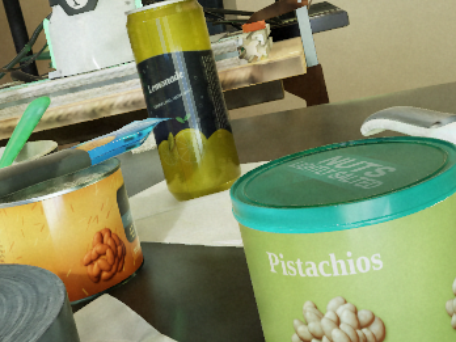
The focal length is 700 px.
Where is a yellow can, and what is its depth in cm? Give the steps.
Pixel: (181, 59)
Opposite edges: (146, 108), (222, 89)
Size in the image = sqrt((222 - 146)^2 + (108 - 89)^2) = 78 px
Real size: about 5.7 cm
Distance = focal length * real size / size in the image = 700 * 5.7 / 78 = 51.2 cm
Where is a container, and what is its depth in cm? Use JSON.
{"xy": [408, 269], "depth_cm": 22.6}
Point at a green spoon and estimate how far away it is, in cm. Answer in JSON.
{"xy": [37, 105], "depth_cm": 58.3}
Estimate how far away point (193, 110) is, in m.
0.490
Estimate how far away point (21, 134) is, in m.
0.555
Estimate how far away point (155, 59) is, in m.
0.487
